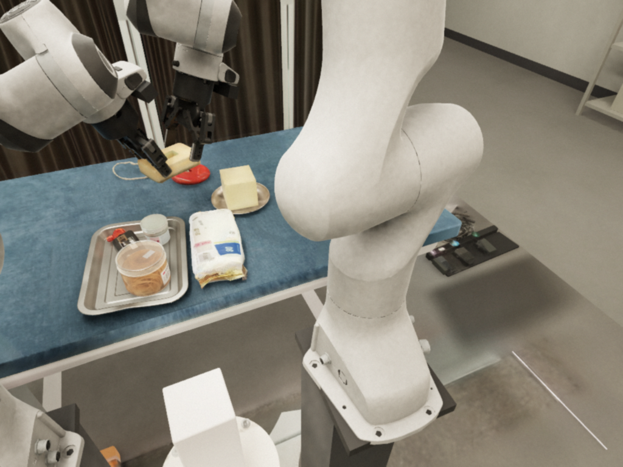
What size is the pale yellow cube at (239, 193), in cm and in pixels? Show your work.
True span ≈ 9.9 cm
Opposite edges: (236, 167), (242, 208)
Apparent span = sqrt((242 - 236)^2 + (208 - 167)^2) = 41 px
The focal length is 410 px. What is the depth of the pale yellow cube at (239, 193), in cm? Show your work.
Distance = focal length * true span / apparent span = 410 * 9.9 / 41 = 99.0 cm
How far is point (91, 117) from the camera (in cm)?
67.4
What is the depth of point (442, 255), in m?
1.957
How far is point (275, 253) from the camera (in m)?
0.850
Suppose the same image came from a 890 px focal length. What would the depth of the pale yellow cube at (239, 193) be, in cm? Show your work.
Distance = focal length * true span / apparent span = 890 * 9.9 / 41 = 214.9 cm
